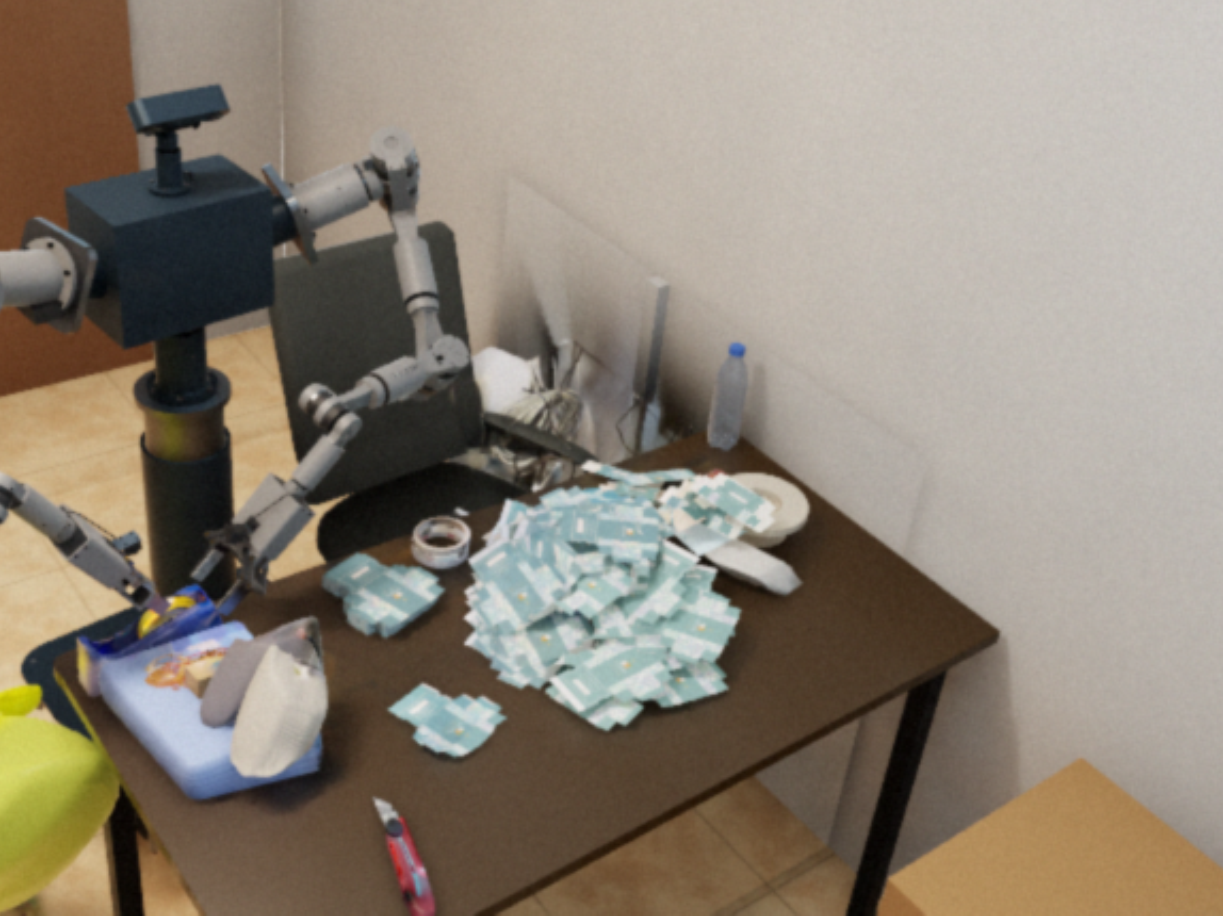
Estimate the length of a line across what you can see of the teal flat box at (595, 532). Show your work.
True span ≈ 16.2 cm
Edges: (560, 532), (658, 532)
Span in the image = 658 - 560 = 98 px
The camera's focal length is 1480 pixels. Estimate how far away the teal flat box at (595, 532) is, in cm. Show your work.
Distance = focal length × true span / span in the image = 1480 × 16.2 / 98 = 244.7 cm
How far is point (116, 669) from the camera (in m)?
2.097
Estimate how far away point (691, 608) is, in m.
2.364
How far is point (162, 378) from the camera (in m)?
2.490
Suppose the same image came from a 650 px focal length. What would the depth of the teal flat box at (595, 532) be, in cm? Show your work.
Distance = focal length × true span / span in the image = 650 × 16.2 / 98 = 107.4 cm
